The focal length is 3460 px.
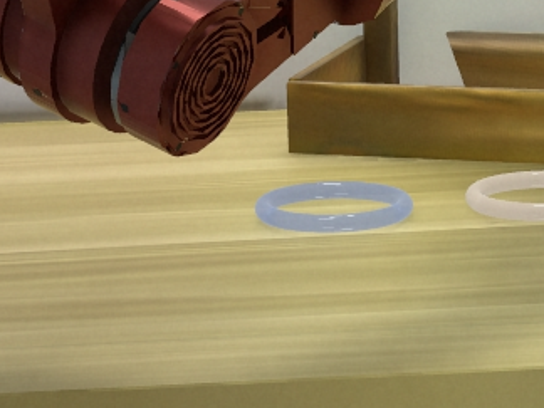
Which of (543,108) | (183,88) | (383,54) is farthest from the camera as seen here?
(383,54)

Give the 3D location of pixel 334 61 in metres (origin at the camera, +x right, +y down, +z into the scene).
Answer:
(0.032, -0.073, 1.764)

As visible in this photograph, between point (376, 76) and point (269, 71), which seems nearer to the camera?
point (269, 71)

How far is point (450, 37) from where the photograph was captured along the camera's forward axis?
71.80 inches

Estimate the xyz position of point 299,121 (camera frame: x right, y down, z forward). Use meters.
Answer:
(0.014, -0.041, 1.709)

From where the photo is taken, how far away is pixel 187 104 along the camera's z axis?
1257 mm

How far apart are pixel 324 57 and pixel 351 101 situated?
71mm

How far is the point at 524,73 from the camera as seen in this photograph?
5.956ft

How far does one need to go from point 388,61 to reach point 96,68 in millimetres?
568

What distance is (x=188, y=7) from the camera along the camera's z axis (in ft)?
4.102

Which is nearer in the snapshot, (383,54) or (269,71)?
(269,71)

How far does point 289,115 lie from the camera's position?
1.710 m

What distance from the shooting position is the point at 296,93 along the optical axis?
170.6 centimetres

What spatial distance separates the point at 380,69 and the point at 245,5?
1.789ft

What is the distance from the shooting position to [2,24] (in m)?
1.277

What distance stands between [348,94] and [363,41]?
0.116 m

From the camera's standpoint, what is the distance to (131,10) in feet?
4.133
